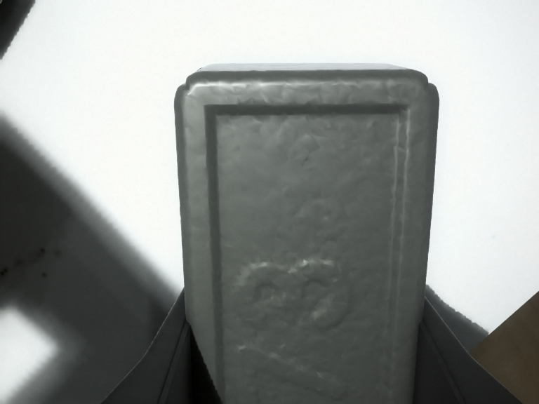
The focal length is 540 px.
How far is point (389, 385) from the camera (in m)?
0.12
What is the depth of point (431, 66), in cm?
14.3
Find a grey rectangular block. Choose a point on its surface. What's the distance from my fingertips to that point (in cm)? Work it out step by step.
Where the fingertips would meet: at (302, 299), depth: about 13.0 cm
Grey rectangular block: at (293, 151), depth: about 10.2 cm
Ahead = object depth - fingertip depth = 10.2 - 13.0 = -2.8 cm
Right of the fingertips: about -0.4 cm
Down from the fingertips: about -3.3 cm
Total distance = sqrt(ahead^2 + right^2 + down^2) = sqrt((-2.8)^2 + (-0.4)^2 + (-3.3)^2) = 4.3 cm
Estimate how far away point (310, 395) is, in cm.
11.6
